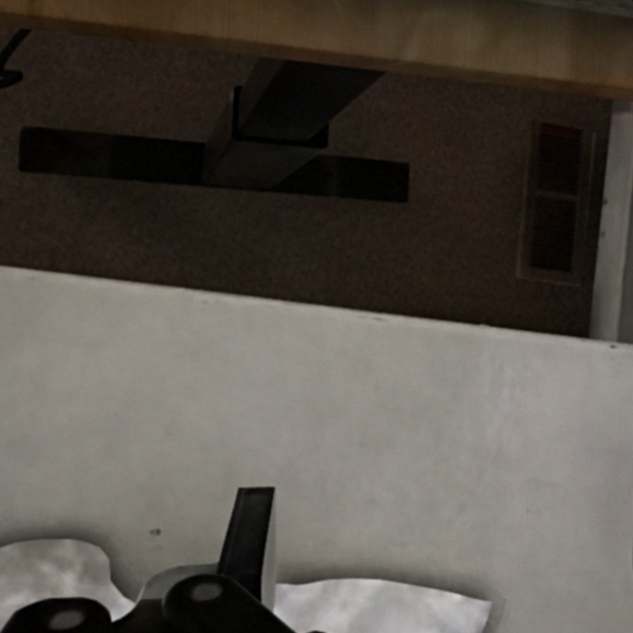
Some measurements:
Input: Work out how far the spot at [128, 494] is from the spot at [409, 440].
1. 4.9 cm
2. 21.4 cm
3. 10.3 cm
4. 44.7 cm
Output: 3
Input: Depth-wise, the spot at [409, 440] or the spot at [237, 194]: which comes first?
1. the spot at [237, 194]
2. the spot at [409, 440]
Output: 2
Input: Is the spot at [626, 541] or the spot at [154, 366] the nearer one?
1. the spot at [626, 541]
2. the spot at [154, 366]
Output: 2
